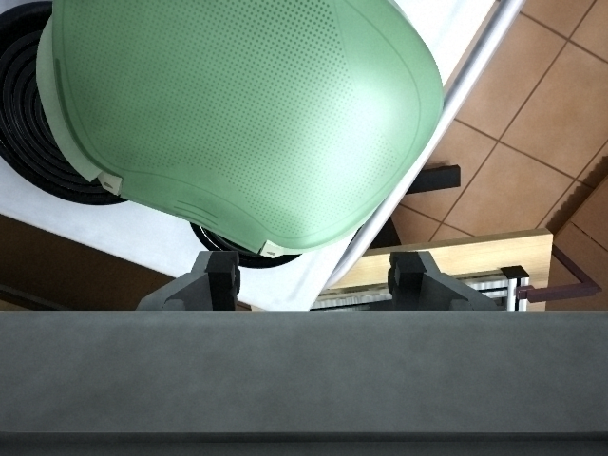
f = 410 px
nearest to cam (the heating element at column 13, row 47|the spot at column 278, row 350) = spot at column 278, row 350
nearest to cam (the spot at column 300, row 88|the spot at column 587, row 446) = spot at column 587, row 446
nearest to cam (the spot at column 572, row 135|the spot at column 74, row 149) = spot at column 74, row 149
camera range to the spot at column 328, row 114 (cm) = 28.3
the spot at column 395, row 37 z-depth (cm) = 27.6
